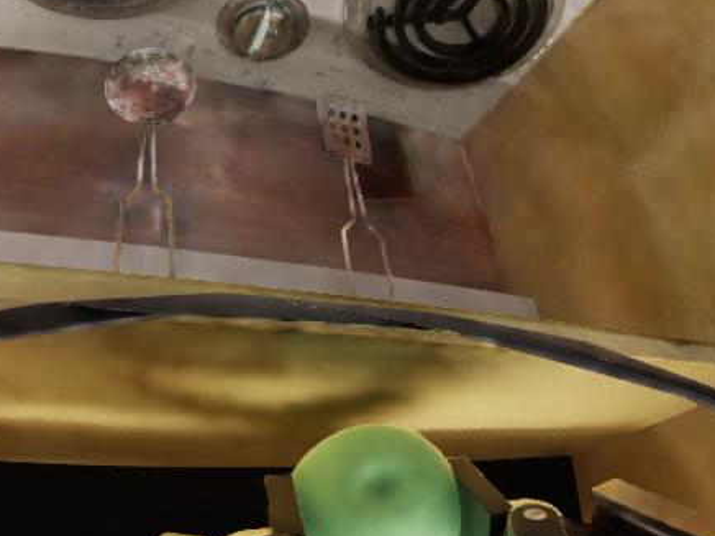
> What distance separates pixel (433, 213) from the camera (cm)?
41.1 cm
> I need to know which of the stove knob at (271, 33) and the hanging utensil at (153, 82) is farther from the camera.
the stove knob
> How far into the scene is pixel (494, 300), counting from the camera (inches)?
14.2 in
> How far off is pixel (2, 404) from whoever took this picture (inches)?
5.3 in
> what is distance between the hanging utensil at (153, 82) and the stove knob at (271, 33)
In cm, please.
8.4 cm
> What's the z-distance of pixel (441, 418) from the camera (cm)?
20.3 cm
